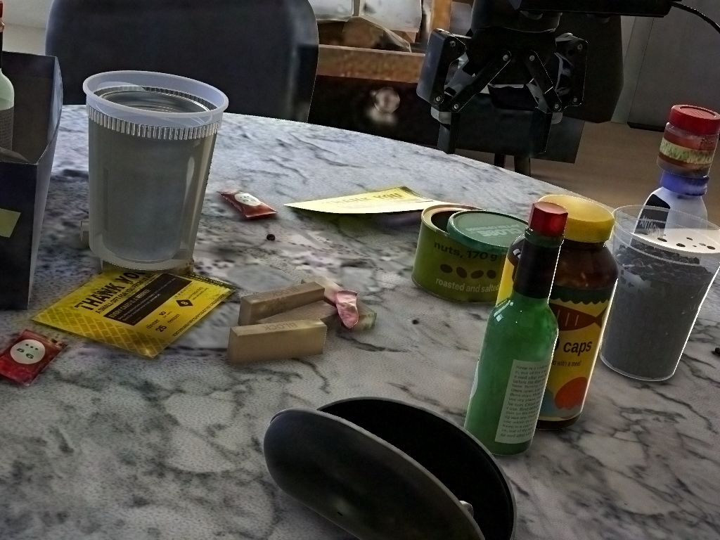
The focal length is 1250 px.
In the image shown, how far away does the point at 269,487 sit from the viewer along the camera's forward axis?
0.78 meters

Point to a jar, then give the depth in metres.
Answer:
(677,155), 1.068 metres

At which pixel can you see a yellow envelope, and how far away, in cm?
[122, 299], 98.9 cm

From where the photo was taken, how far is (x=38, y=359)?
2.870 ft

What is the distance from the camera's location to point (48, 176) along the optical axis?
3.237 ft

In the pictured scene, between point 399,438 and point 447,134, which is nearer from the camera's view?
point 399,438

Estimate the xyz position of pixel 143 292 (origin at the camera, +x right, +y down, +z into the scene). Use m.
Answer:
(-0.175, 0.018, 1.008)

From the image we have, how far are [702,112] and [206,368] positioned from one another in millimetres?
488

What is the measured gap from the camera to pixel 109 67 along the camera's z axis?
211.6 centimetres

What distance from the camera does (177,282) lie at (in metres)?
1.03

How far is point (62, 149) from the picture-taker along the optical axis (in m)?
1.29

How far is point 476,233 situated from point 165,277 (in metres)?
0.27

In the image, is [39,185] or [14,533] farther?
[39,185]

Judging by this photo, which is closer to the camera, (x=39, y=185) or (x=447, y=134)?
(x=39, y=185)

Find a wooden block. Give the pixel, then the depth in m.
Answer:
[248, 346], 0.921 m

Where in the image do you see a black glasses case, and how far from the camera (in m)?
(351, 479), 0.696 m

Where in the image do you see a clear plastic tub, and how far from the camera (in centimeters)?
(126, 228), 99.5 centimeters

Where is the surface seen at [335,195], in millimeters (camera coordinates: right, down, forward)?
(-26, -78, 1298)

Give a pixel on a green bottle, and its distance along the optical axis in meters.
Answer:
(530, 352), 0.829 meters

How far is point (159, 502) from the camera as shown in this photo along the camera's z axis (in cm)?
75.0

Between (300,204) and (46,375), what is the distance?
1.416 feet

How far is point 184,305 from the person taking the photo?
1.00 m

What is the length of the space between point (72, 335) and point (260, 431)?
179 millimetres
